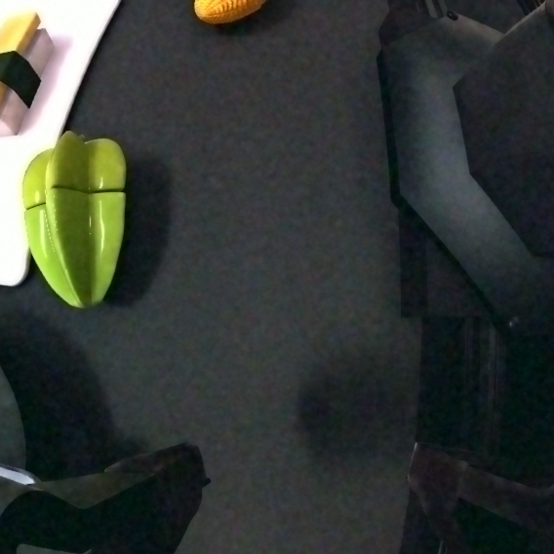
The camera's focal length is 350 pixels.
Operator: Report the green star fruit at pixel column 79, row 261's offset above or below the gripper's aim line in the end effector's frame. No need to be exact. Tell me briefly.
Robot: You'd move 7 centimeters up.
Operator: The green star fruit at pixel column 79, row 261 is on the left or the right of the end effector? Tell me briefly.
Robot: Left.
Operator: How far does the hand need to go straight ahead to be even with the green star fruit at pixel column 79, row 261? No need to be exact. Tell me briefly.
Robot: Around 2 centimeters forward.
